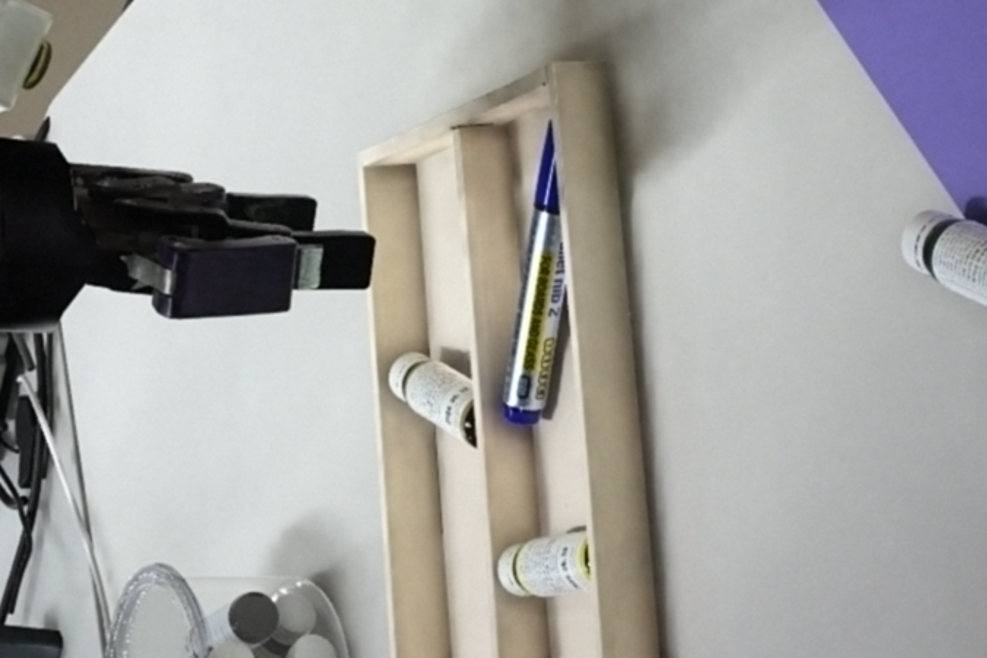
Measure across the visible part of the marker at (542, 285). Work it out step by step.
Physical span ≈ 9.3 cm
Opposite edges: (520, 425), (555, 207)
Span in pixels = √((555 − 520)² + (425 − 207)²) = 221 px
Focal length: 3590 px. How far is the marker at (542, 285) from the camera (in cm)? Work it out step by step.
Distance from the camera = focal length × physical span / span in pixels = 3590 × 9.3 / 221 = 151.1 cm
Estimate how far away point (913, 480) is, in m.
1.232
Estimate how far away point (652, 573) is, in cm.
138.5
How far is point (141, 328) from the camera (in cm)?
186.6
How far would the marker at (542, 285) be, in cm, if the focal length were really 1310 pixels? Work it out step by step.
Distance from the camera = focal length × physical span / span in pixels = 1310 × 9.3 / 221 = 55.1 cm
